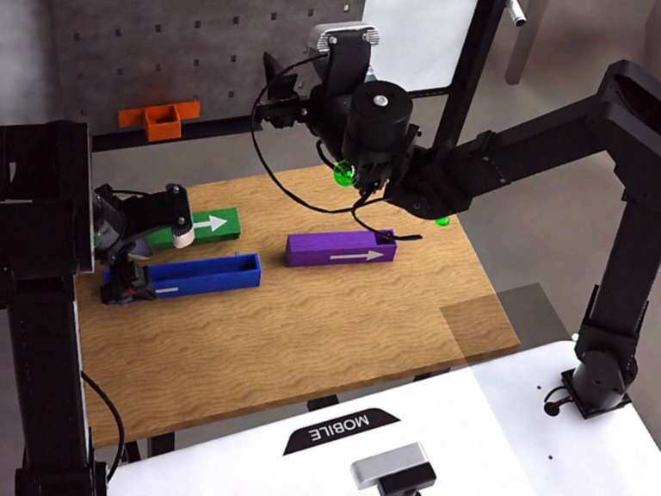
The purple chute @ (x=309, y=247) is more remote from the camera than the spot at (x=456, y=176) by 0.3 meters.
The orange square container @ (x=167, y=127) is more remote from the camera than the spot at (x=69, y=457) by 0.5 meters.
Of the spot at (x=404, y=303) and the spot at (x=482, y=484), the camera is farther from the spot at (x=404, y=303).
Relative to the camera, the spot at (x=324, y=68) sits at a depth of 1.2 meters.
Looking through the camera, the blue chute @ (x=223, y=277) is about 1.3 meters away.
